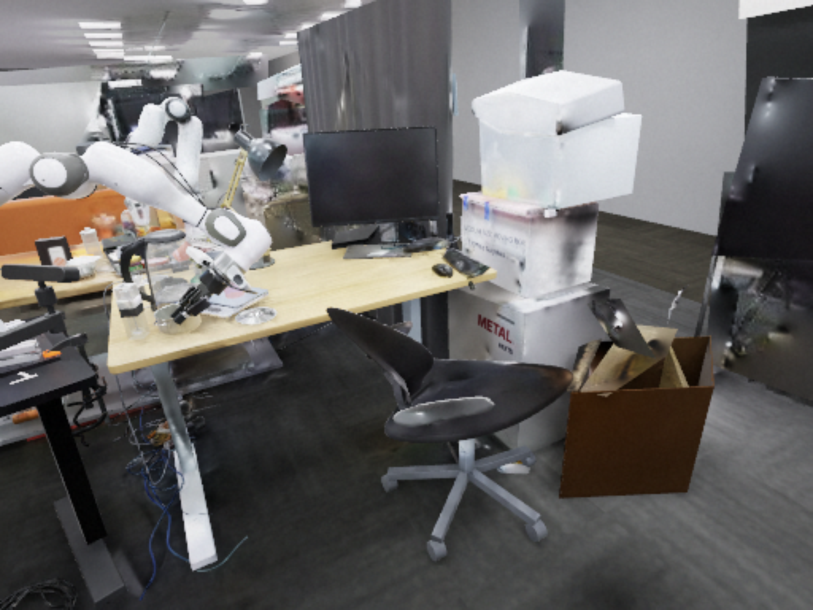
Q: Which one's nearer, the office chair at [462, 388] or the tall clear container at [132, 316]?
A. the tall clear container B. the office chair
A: A.
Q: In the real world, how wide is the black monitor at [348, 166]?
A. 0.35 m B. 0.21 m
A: A.
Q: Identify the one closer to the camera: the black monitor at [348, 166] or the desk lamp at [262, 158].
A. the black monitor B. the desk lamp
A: B.
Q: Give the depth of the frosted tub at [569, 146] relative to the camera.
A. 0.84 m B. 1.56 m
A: B.
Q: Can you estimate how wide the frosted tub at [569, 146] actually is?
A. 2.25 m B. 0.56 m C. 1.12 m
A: B.
